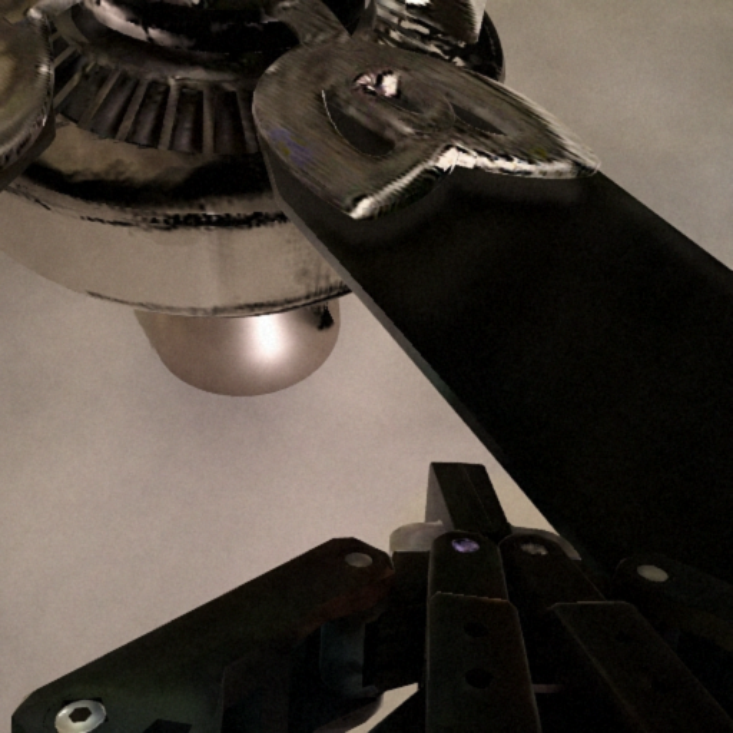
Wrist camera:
What is the distance between the camera and the point at 328,281? I need it in cm. Digits only.
32

I'm checking: the point at 73,246 further than 50 cm from the camera? Reply YES or NO.
NO

Is the point at 487,337 less than 10 cm from the camera? Reply YES or NO.
NO

